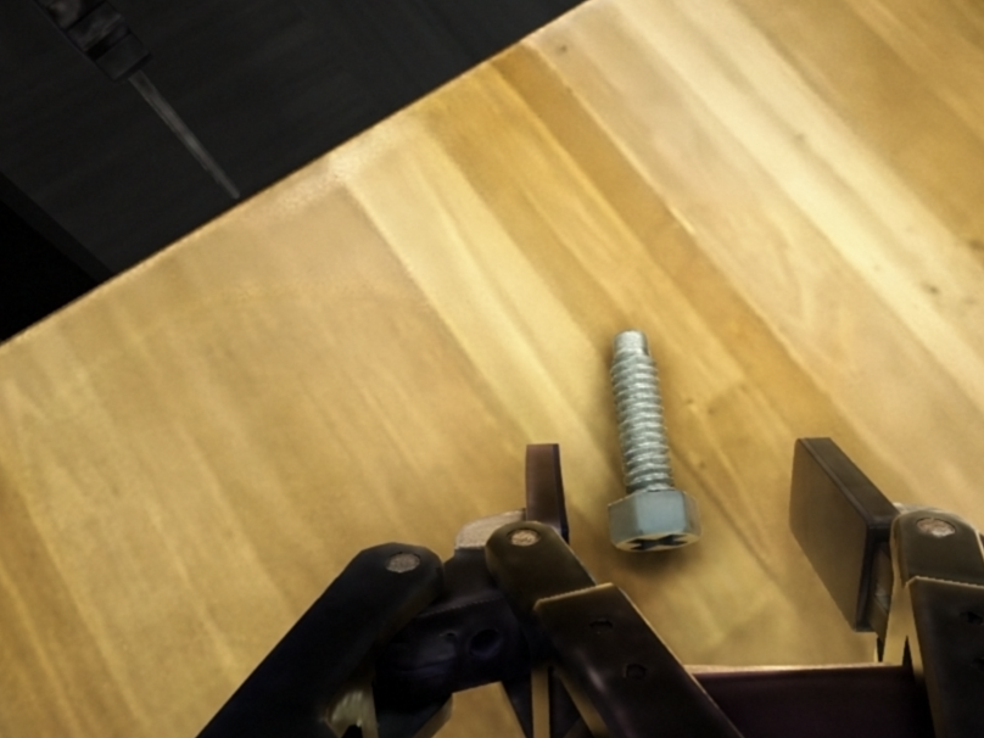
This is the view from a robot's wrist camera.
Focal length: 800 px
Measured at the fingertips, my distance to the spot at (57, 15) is 28.4 centimetres.
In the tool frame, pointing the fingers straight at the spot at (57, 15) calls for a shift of 20.5 centimetres to the left and 10.7 centimetres up.
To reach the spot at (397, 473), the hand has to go left.
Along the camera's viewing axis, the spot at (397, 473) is 19.1 centimetres out.
